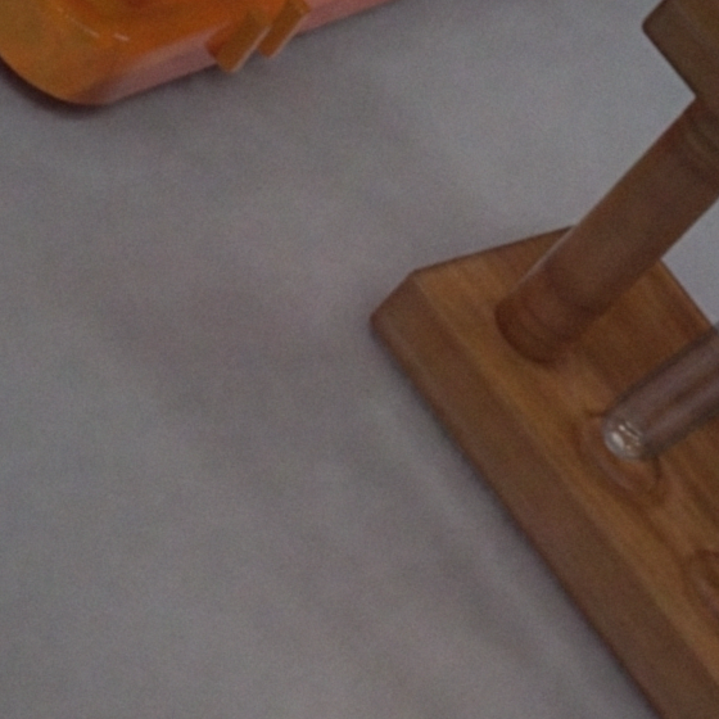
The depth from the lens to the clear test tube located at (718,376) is forty-six centimetres.
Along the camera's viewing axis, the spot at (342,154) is fifty-one centimetres out.
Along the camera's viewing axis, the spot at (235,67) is forty-nine centimetres out.
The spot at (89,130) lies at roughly forty-seven centimetres from the camera.
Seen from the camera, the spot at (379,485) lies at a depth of forty-six centimetres.
